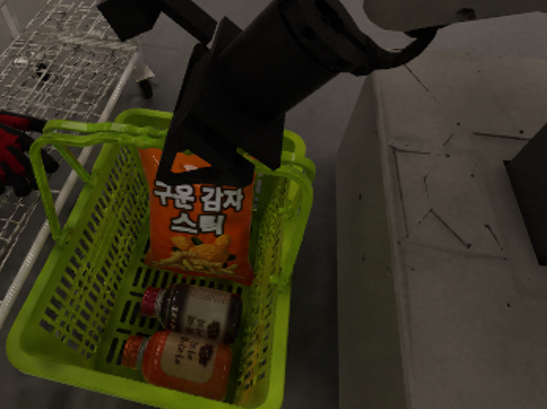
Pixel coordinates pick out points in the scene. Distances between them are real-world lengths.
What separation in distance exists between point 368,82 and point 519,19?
802mm

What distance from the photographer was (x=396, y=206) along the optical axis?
0.415m

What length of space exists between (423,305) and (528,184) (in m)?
0.168

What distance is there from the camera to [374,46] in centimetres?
23.5

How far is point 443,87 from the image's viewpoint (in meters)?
0.525

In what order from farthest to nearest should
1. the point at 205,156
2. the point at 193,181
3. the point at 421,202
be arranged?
the point at 421,202 > the point at 193,181 > the point at 205,156

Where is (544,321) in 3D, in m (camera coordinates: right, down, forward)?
(0.207, 0.090, 0.369)

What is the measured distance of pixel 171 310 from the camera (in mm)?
495

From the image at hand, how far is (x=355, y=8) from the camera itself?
107.0 cm

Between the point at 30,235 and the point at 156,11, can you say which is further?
the point at 30,235

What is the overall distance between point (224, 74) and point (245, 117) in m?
0.029

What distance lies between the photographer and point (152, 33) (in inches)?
36.32

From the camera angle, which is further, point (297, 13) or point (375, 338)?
point (375, 338)

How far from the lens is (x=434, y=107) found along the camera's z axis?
503 mm

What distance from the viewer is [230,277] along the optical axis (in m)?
0.589

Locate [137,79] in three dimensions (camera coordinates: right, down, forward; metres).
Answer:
(-0.273, -0.251, 0.738)

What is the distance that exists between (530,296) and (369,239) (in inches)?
5.34
